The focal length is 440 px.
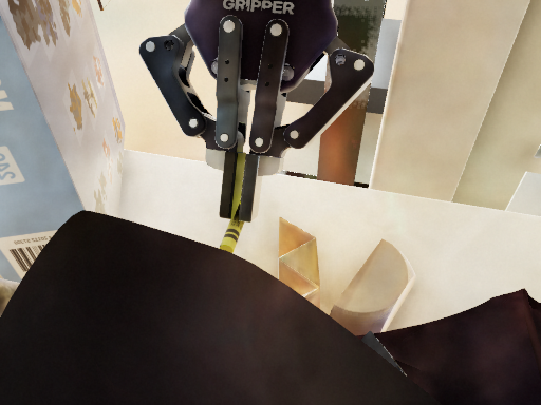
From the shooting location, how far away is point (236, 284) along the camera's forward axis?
12.8 cm

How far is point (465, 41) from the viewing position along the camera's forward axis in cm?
22.3

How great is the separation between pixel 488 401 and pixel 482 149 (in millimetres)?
205

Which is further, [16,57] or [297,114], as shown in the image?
[297,114]

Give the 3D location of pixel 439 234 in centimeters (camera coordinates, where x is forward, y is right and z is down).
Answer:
(27.5, 10.6, 2.0)

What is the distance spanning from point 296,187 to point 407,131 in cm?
8.3

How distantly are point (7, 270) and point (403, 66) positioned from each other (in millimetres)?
241

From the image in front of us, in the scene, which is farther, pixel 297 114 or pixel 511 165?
pixel 297 114

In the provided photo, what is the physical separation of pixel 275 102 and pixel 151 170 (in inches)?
5.20

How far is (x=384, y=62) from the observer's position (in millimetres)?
1417

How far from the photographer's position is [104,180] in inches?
10.32

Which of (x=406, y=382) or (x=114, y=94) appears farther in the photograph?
(x=114, y=94)

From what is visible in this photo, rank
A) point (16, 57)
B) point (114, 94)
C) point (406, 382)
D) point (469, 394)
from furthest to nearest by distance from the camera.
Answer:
point (114, 94) > point (16, 57) > point (469, 394) > point (406, 382)

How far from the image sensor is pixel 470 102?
24.5 centimetres

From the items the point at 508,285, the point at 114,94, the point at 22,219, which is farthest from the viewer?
the point at 114,94

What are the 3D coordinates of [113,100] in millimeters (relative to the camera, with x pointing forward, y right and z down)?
(325, -116, -76)

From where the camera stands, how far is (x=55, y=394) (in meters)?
0.126

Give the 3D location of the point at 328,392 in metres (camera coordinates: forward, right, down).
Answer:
(0.115, 0.015, 0.050)

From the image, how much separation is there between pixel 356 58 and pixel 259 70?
50 millimetres

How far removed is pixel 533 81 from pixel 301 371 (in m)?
0.227

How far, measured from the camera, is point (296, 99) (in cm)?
141.1

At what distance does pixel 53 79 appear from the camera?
19.3cm

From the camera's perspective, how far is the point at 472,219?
0.929ft
